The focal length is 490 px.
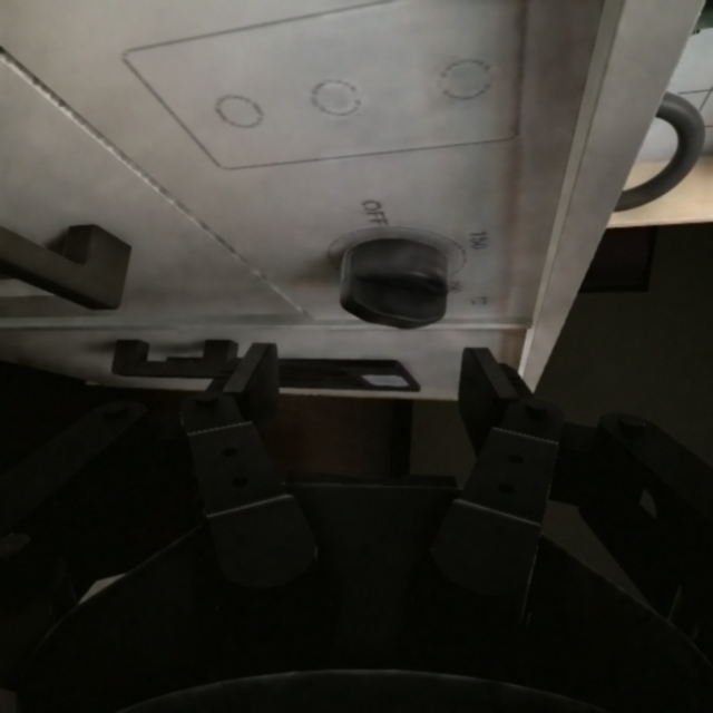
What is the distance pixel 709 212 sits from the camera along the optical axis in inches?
19.43

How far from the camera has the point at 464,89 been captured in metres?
0.10

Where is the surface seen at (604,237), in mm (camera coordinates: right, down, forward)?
(868, -416, 1724)

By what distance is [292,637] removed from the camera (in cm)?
5.8

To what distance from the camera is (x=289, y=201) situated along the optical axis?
152 millimetres

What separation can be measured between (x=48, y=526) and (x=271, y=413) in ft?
0.24

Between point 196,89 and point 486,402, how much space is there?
0.10 m

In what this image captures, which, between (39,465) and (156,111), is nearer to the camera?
(39,465)

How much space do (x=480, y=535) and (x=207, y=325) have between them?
25.6 cm

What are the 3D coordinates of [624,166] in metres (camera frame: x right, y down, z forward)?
(0.058, -0.041, 0.107)

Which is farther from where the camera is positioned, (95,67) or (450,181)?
(450,181)

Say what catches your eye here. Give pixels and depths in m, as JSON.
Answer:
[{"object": "oven knob", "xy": [403, 294], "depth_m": 0.180}, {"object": "tap spout", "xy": [675, 172], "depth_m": 0.448}]

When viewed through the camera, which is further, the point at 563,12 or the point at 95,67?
the point at 95,67

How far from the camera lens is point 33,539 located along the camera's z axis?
7.9 centimetres

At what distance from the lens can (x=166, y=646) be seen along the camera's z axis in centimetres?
5.8

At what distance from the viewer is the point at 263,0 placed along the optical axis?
0.283 feet

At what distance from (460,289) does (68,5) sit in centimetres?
16.1

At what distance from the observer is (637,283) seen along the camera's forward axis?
1.78 metres
